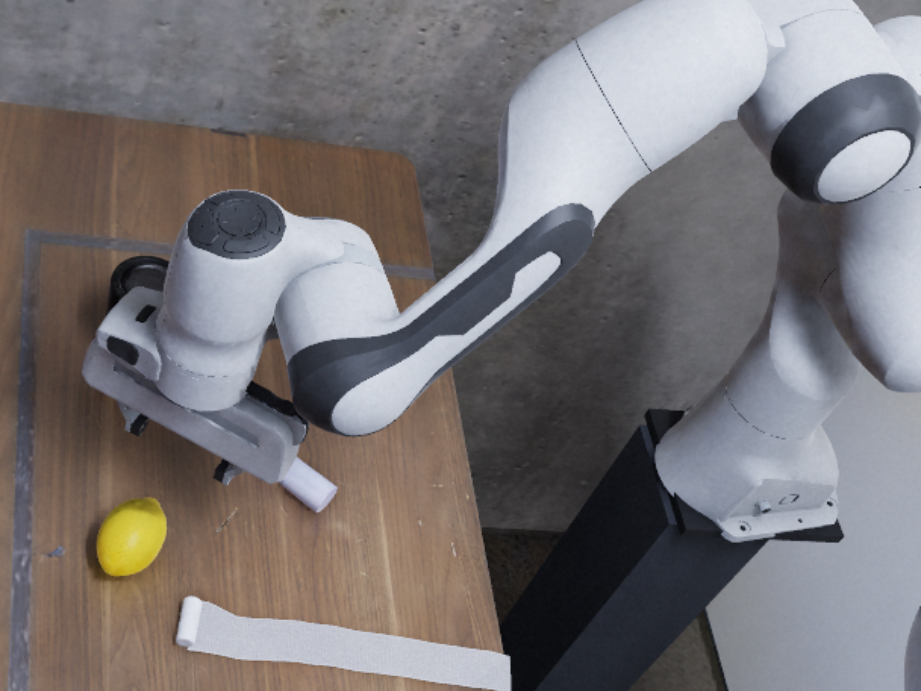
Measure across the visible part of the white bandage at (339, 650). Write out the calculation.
True span ≈ 33.1 cm
Opposite edges: (179, 621), (510, 681)
Span in the image = sqrt((510 - 179)^2 + (681 - 621)^2) = 336 px
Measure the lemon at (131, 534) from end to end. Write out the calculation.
True span ≈ 7.2 cm
Opposite edges: (131, 498), (131, 574)
Span in the image = 574 - 498 = 76 px
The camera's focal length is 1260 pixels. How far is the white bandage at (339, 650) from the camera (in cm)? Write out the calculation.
Distance = focal length * true span / span in the image = 1260 * 33.1 / 336 = 124.1 cm
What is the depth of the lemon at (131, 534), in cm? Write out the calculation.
Distance = focal length * true span / span in the image = 1260 * 7.2 / 76 = 119.4 cm
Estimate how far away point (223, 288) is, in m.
0.925
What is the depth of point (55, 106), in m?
1.568
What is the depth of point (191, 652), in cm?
118.2
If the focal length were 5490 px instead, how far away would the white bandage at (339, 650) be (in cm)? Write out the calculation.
Distance = focal length * true span / span in the image = 5490 * 33.1 / 336 = 540.8 cm
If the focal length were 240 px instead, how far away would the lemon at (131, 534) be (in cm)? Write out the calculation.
Distance = focal length * true span / span in the image = 240 * 7.2 / 76 = 22.7 cm
